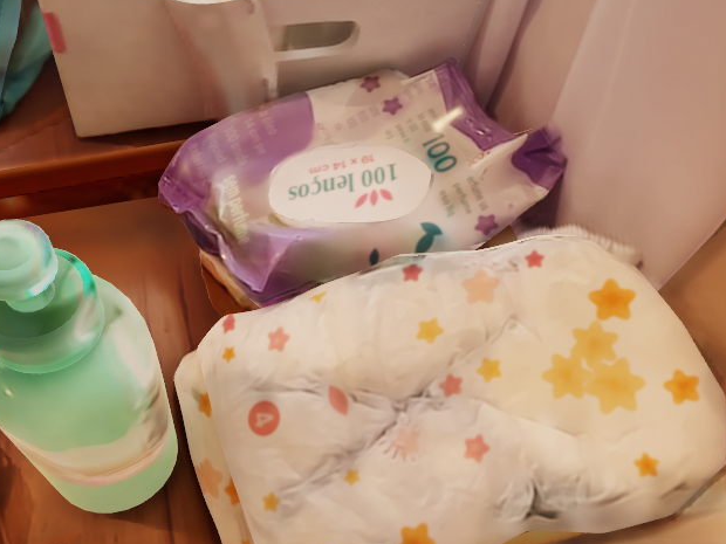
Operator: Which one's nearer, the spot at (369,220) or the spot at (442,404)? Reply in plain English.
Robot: Pretty sure it's the spot at (442,404).
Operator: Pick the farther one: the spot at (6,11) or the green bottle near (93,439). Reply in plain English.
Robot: The spot at (6,11) is farther.
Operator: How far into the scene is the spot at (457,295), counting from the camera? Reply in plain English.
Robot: Maybe 29.5 cm.
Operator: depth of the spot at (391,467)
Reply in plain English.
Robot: Depth: 26.3 cm.
